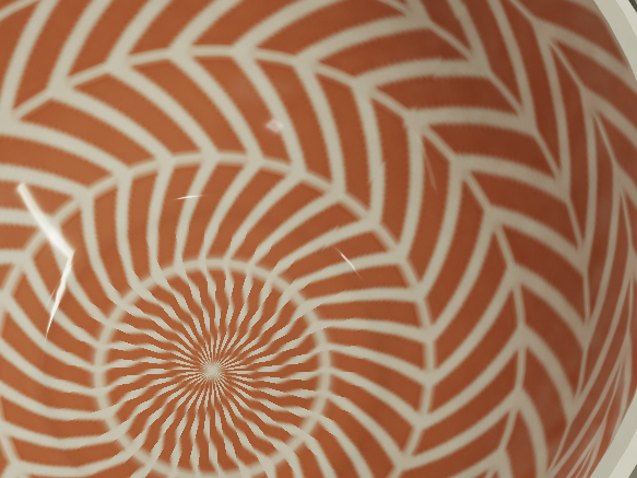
Input: Would you say the spot at (531, 338) sits under 500 mm away from the camera? Write 1 for yes and 0 for no.
Output: 1
Input: How much distance separates the camera from the spot at (533, 234), in mm? Tell me briefly.
Output: 345 mm.
Input: Estimate the true distance between the spot at (192, 212) and the spot at (531, 338). Answer in mm. Answer in a sentence.
Output: I'd say 51 mm.
Input: Range to the spot at (217, 38), in mm? Answer in a sentence.
Output: The spot at (217, 38) sits about 358 mm away.
Input: So how far away from us is the spot at (393, 161) in this picture, in mm? Answer in a sentence.
Output: I'd say 358 mm.
Input: How far away does the spot at (575, 129) sit from the point where this was shot, in mm? Tell me briefly.
Output: About 332 mm from the camera.
